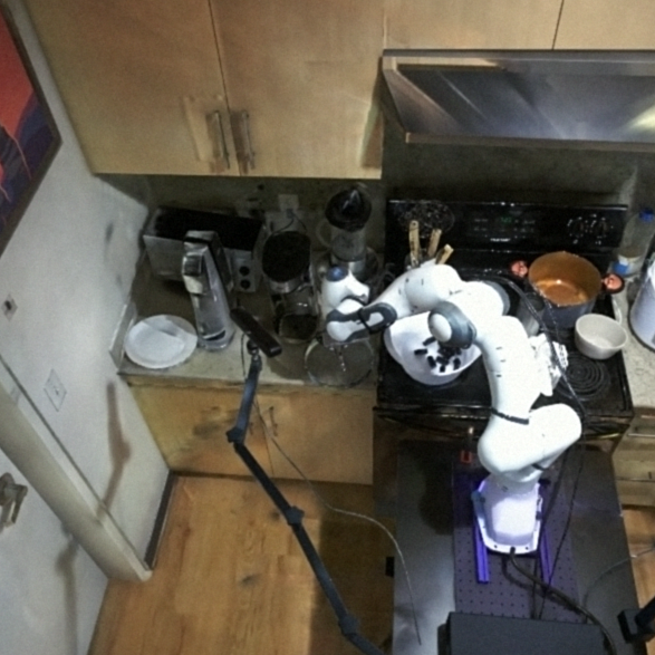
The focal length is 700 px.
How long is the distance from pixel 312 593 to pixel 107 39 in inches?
80.34

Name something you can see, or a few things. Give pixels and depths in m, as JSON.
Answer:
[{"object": "small beige bowl", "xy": [604, 338], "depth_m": 2.228}]

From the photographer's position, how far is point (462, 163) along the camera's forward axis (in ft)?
7.355

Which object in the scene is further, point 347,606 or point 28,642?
point 347,606

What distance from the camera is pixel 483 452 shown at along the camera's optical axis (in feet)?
5.256

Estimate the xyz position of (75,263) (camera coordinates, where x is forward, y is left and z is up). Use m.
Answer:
(1.977, 0.722, 0.182)

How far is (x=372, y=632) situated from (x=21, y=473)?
1.380m

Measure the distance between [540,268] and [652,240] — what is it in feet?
1.340

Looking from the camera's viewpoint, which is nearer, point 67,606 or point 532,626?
point 532,626

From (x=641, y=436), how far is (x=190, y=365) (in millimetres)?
1493

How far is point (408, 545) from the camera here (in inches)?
74.24

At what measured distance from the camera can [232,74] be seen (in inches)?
68.41

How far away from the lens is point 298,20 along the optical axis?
5.285 ft

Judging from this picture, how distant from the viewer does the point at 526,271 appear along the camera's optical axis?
2226 millimetres

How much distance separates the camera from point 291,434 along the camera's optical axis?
258.9cm

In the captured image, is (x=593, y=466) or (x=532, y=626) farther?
(x=593, y=466)

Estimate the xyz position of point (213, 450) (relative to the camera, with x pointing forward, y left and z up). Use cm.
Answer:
(274.6, 45.0, -48.4)

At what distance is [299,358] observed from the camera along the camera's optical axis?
230.6 centimetres
